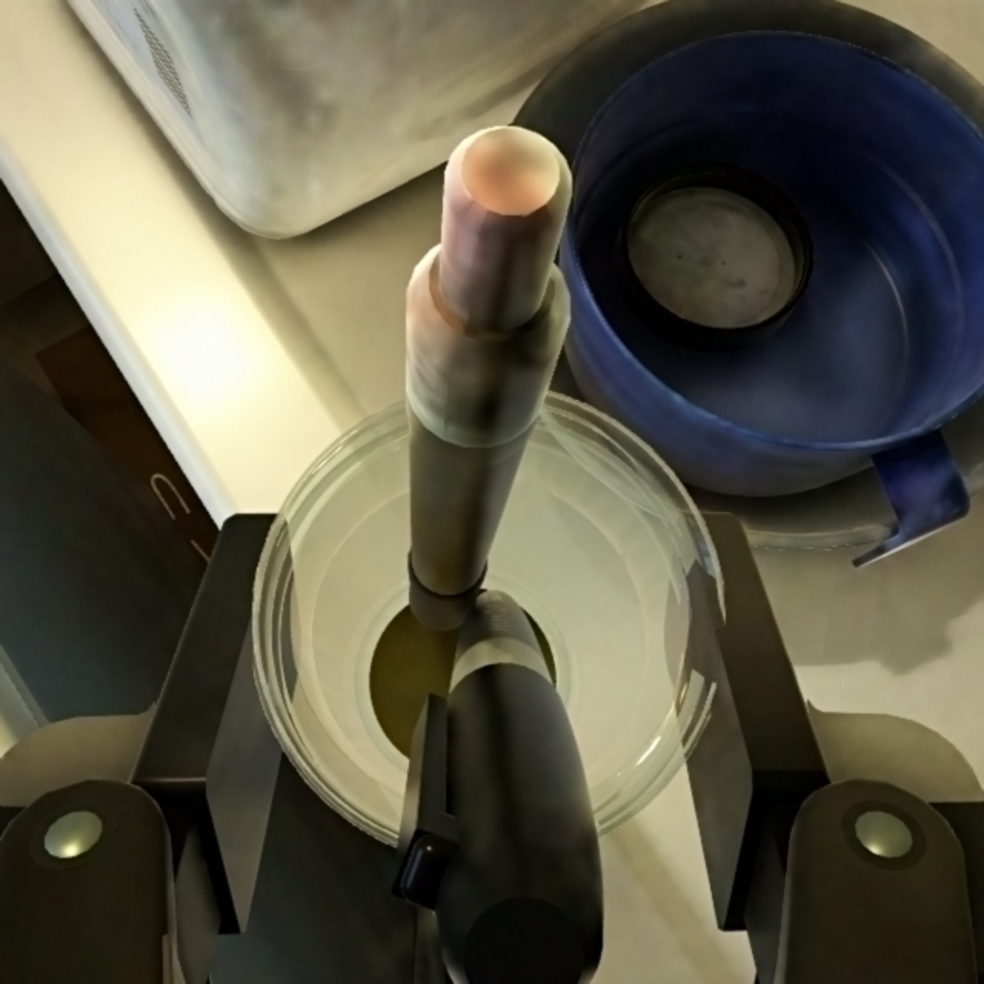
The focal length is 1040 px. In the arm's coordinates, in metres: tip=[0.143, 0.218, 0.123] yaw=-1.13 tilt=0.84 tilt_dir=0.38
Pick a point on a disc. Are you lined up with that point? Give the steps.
Disc: pixel (714, 220)
Going straight down, the gripper lands at: (467, 612)
Gap right in the picture ≈ 0.069 m
Gap up in the picture ≈ 0.114 m
Picture right, in the arm's axes = (cos(yaw), sin(yaw)) = (cos(-1.13), sin(-1.13)) = (0.427, -0.904)
Picture up, in the arm's axes = (-sin(yaw), cos(yaw)) = (0.904, 0.427)
Move = gap right × picture right + gap up × picture up = 0.069 × (0.427, -0.904) + 0.114 × (0.904, 0.427) = (0.133, -0.014) m
Target = tip + move = (0.143, 0.218) + (0.133, -0.014) = (0.276, 0.204) m
Length of the move = √(0.133² + (-0.014)²) = 0.134 m
Lined up (within 0.02 m)? 0.134 ≥ 0.02, so no
